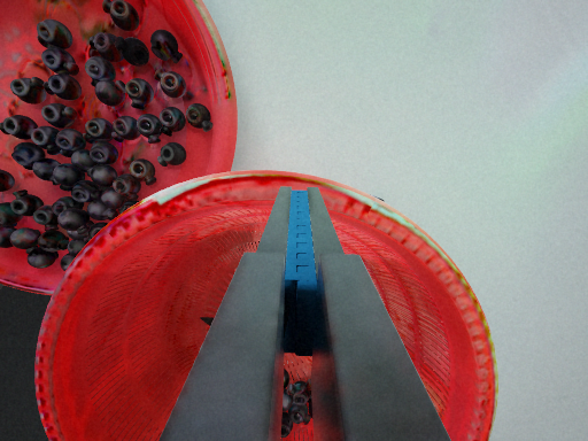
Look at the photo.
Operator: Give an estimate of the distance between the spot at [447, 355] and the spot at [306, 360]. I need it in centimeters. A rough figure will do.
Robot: 11 centimeters
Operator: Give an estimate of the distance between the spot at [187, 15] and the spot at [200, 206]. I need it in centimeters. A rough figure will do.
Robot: 13 centimeters
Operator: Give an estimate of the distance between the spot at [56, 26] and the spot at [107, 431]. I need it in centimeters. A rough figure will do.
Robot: 26 centimeters
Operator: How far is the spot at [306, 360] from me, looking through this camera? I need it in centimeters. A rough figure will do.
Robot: Roughly 23 centimeters.
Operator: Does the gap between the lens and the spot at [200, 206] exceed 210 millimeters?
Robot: no
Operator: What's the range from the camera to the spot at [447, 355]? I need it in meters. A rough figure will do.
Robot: That's 0.15 meters.
